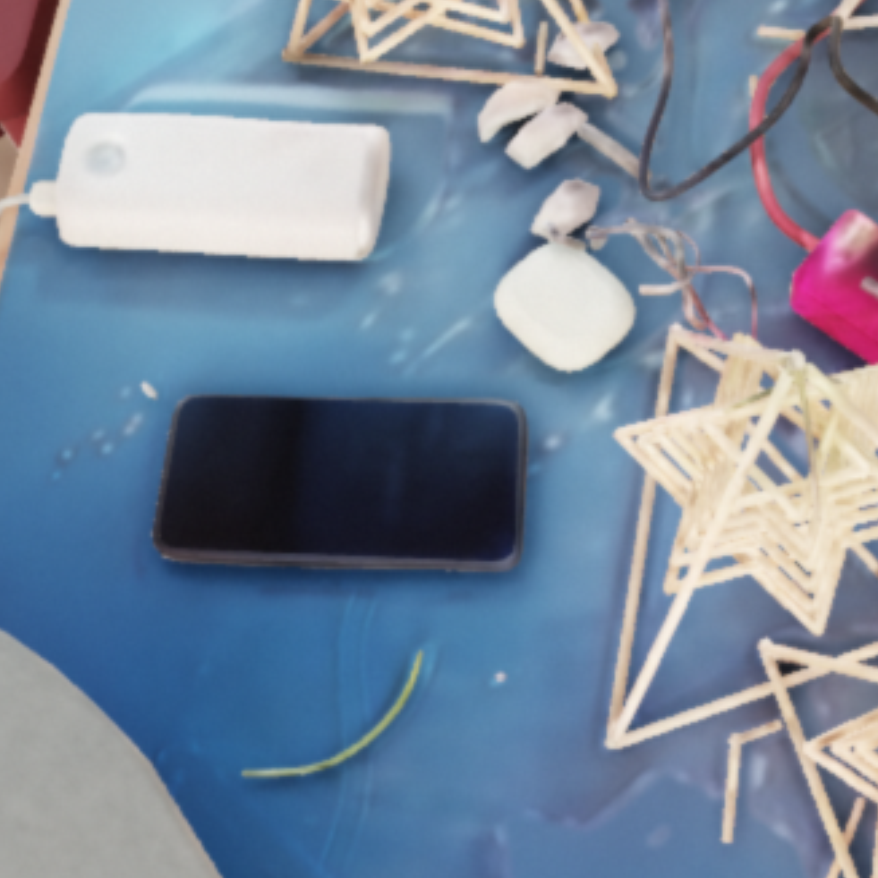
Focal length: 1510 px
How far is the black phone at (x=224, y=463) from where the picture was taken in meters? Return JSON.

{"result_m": 0.687}

